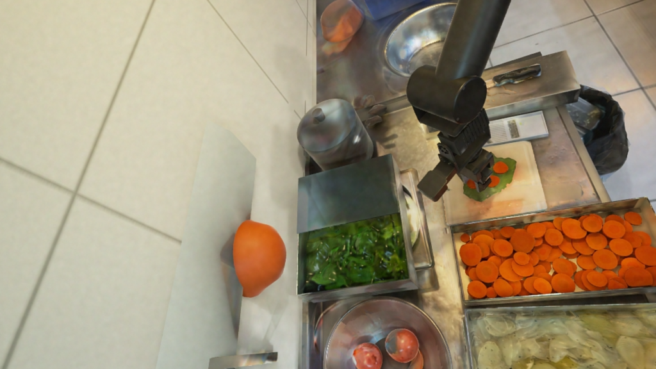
What's the 3D distance the dark cover plate near [336, 191] to the spot at pixel [577, 334]?
Answer: 54.1 centimeters.
Distance, the spot at pixel [189, 285] to the spot at pixel [111, 123]?
Answer: 25.8 centimeters.
From this vantage point, how far off is the dark cover plate near [336, 191]?
Answer: 85.1 centimeters.
Is it the case that the spot at pixel [111, 123] is closer to the camera than the spot at pixel [577, 334]? True or false?
Answer: True.
depth from camera for the spot at pixel [607, 206]
Answer: 70.8 centimeters.
Depth to the spot at pixel [143, 28], please.
Answer: 59.6 centimeters.
